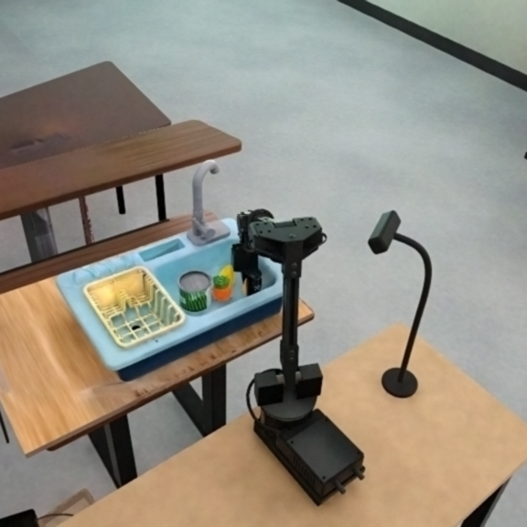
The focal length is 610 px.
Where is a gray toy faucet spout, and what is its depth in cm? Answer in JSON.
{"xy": [211, 165], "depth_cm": 123.0}
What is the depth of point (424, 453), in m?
1.090
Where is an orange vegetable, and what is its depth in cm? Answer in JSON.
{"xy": [219, 289], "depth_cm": 121.9}
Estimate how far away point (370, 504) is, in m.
1.005
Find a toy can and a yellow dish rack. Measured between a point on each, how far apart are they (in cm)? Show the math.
Toy can: at (199, 301), depth ≈ 118.4 cm
Yellow dish rack: at (115, 287), depth ≈ 116.1 cm
Gap across the image ≈ 15.9 cm
Depth gap = 118.4 − 116.1 = 2.3 cm
Total distance = √(gap across the image² + depth gap²) = √(15.9² + 2.3²) = 16.1 cm
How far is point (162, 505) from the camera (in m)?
0.973
